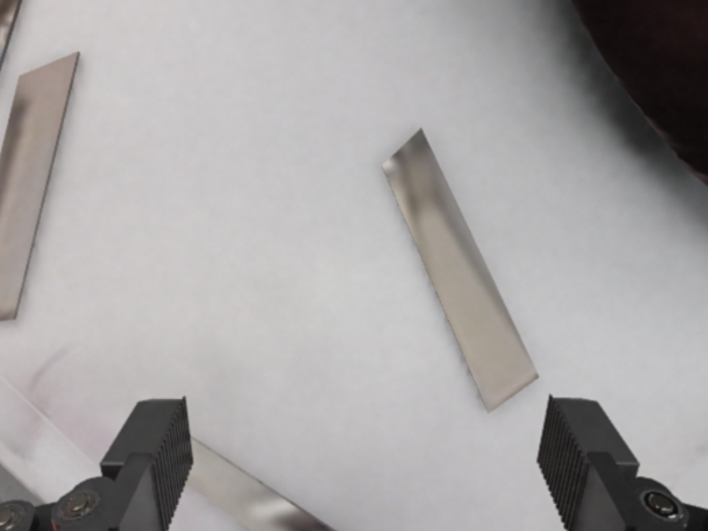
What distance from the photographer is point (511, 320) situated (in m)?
0.209

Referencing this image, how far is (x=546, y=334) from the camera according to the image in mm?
213

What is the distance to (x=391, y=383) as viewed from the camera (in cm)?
21.5

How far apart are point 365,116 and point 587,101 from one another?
85 millimetres

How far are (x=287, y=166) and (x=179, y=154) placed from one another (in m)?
0.042

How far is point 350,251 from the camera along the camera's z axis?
0.686ft

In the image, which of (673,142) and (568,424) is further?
(673,142)

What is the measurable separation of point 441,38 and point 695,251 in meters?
0.128

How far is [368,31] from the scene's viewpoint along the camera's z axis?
0.199 m

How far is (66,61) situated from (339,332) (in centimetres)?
14.6

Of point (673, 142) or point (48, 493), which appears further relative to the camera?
point (48, 493)

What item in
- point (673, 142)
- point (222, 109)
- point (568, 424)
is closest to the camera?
point (568, 424)

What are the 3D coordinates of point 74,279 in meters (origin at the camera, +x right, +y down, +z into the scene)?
(-0.110, 0.005, 0.211)

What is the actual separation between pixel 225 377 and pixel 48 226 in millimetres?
91

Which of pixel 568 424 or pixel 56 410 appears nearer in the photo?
pixel 568 424

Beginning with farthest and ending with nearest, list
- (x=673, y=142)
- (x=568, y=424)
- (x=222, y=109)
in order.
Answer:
1. (x=222, y=109)
2. (x=673, y=142)
3. (x=568, y=424)

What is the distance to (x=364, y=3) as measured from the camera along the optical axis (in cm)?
19.8

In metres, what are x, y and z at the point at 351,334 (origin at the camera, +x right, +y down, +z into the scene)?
(-0.001, 0.027, 0.213)

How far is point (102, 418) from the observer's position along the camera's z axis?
8.57 inches

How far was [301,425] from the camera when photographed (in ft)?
0.714

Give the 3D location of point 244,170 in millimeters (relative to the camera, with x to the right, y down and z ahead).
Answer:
(-42, -37, 206)

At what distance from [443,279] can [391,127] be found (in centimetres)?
6.2

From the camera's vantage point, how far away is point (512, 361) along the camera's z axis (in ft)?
0.694
